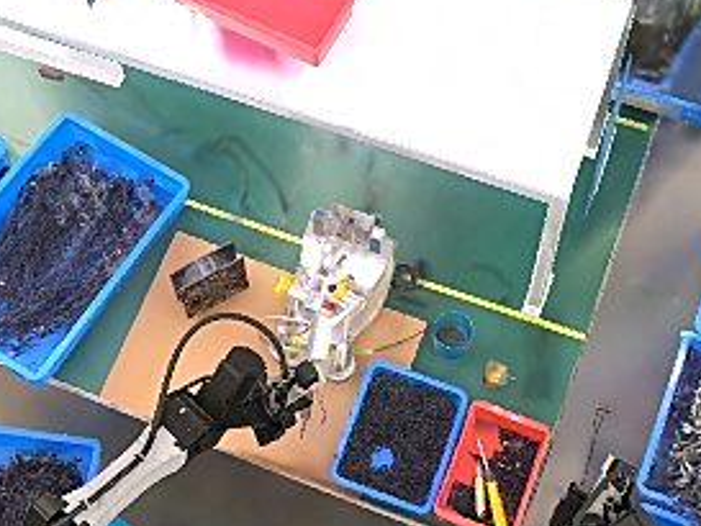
Need depth of the point at x=222, y=252 from the camera. A rough figure will do.
Answer:
The camera is 8 feet from the point at x=222, y=252.
Tell me the distance from the camera to the point at x=681, y=463. A rough figure will do.
Answer:
7 feet from the camera.
How far is the point at x=137, y=447 from where the picture was taken? A rough figure will do.
Answer:
6 feet.
What's the distance to the point at x=684, y=345 from the camera position? A rough figure will do.
Answer:
Roughly 7 feet from the viewpoint.
Find the depth of the point at x=614, y=481. A rough figure will do.
Answer:
The camera is 7 feet from the point at x=614, y=481.
What's the camera depth reading for the point at x=160, y=211? A rough figure will do.
Answer:
Approximately 8 feet.
